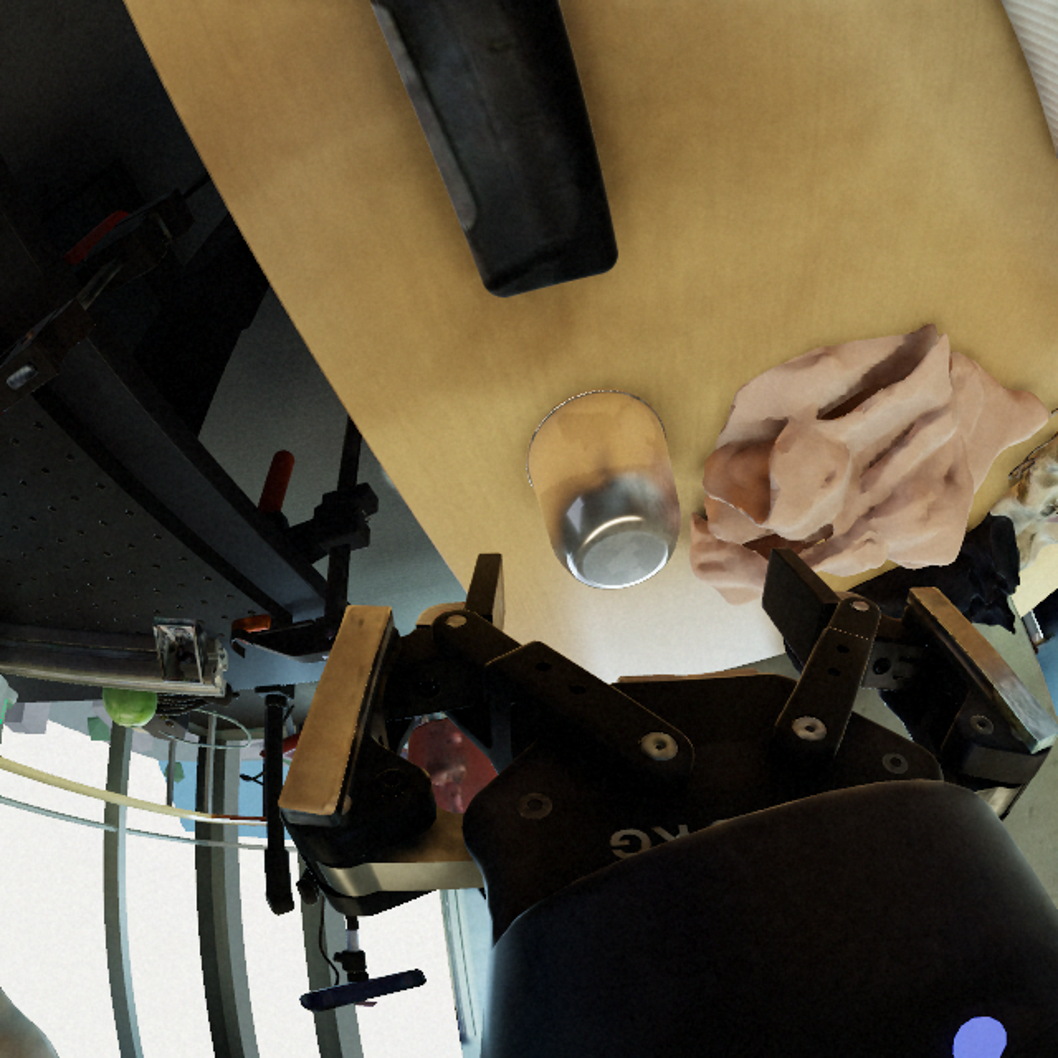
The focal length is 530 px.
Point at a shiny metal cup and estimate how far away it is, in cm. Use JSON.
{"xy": [612, 445], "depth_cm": 21.7}
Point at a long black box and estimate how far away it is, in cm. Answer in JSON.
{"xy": [509, 179], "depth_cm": 12.0}
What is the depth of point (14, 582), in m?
0.26
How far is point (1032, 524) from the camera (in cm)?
39.6
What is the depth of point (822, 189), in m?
0.15
